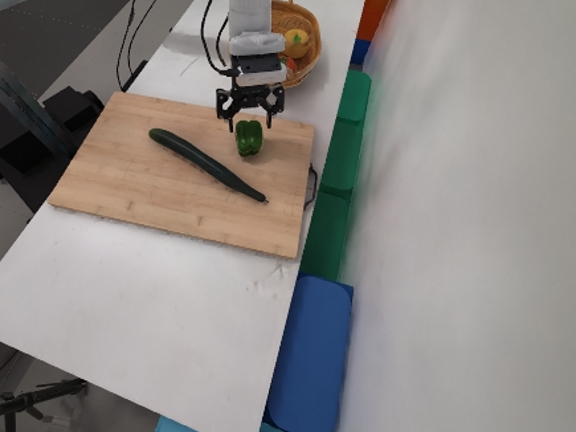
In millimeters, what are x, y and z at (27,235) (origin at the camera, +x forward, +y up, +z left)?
(561, -40, 575)

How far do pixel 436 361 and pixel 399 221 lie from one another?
9.75 inches

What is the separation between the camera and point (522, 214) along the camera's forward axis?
0.29 meters

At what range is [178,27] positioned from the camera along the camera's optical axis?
86.1 cm

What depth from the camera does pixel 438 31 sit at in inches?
23.95

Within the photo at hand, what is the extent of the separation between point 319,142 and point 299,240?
0.27 metres

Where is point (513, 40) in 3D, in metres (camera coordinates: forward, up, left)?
(0.363, 0.214, -0.260)

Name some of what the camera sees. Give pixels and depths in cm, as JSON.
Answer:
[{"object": "green bell pepper", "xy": [248, 130], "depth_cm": 64.1}, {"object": "dark green cucumber", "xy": [176, 147], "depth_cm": 62.7}]

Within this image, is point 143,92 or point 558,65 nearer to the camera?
point 558,65

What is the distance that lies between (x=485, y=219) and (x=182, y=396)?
1.718 ft

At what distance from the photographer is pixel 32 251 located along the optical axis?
55.2 centimetres

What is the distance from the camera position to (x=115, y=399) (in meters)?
0.93

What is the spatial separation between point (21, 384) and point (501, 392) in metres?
1.27

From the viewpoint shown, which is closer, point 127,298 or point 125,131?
point 127,298

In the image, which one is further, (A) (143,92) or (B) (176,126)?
(A) (143,92)

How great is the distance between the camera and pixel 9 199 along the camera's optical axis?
42.56 inches

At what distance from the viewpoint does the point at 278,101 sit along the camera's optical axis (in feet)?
1.95

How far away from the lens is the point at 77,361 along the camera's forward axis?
50.6cm
